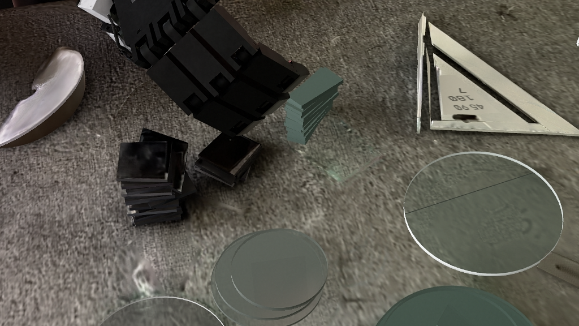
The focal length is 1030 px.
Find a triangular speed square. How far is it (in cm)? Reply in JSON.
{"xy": [486, 116], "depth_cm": 119.6}
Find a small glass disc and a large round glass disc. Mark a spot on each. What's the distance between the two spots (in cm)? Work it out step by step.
Small glass disc: at (292, 269), depth ≈ 104.7 cm
Large round glass disc: at (498, 195), depth ≈ 112.3 cm
Difference across the image ≈ 23.8 cm
Depth difference = 112.3 - 104.7 = 7.6 cm
Total distance = √(difference across the image² + depth difference²) = √(23.8² + 7.6²) = 25.0 cm
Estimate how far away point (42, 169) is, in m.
1.16
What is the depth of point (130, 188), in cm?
105.3
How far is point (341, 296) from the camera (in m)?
1.04
